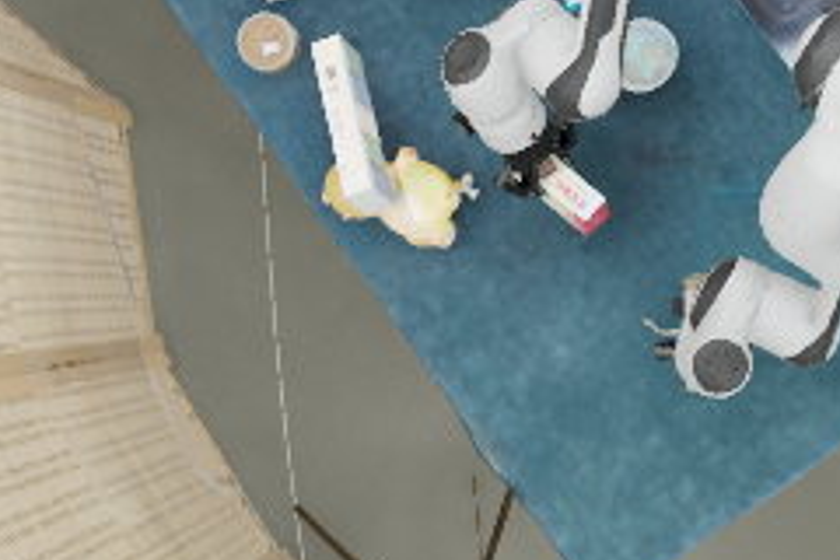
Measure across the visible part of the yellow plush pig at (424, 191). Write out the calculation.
Real size ≈ 10.6 cm
Opposite edges: (405, 233), (436, 168)
Size in pixels = √((436 - 405)² + (233 - 168)²) = 72 px
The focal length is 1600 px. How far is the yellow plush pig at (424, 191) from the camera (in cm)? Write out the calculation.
Depth = focal length · real size / size in pixels = 1600 · 10.6 / 72 = 235.6 cm
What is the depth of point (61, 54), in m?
3.195
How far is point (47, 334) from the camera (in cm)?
258.4
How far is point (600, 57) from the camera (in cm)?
187.8
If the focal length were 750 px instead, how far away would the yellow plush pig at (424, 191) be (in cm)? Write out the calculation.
Depth = focal length · real size / size in pixels = 750 · 10.6 / 72 = 110.4 cm
